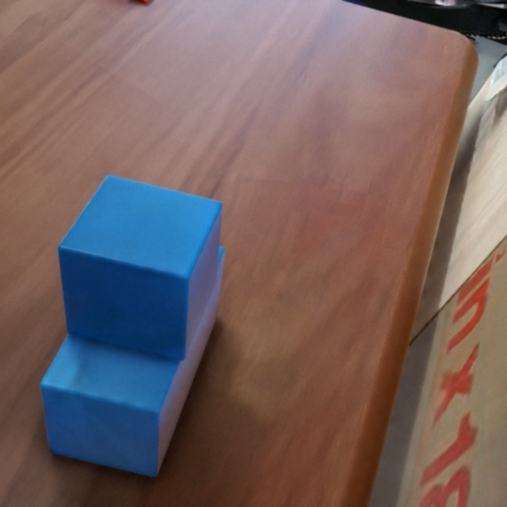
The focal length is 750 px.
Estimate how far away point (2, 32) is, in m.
0.341
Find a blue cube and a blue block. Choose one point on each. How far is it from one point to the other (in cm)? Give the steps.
Blue cube: pixel (155, 241), depth ≈ 17.0 cm
Blue block: pixel (101, 379), depth ≈ 17.5 cm
Offset in the image plane ≈ 3.5 cm
Depth offset = 17.5 - 17.0 = 0.5 cm
Total distance = √(offset in the image plane² + depth offset²) = √(3.5² + 0.5²) = 3.5 cm
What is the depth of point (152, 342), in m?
0.179
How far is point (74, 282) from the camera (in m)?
0.170
